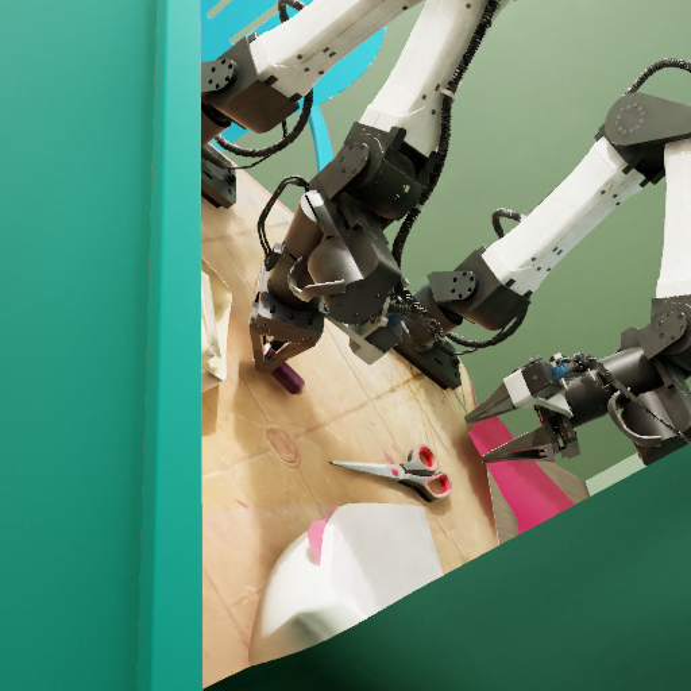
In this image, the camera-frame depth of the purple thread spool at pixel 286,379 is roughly 1.63 metres.
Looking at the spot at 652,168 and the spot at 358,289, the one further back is the spot at 652,168.
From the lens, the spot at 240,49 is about 1.62 metres away.
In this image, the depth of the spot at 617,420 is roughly 1.67 metres.
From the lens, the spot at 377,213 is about 1.52 metres away.
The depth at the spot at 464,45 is 1.47 metres.
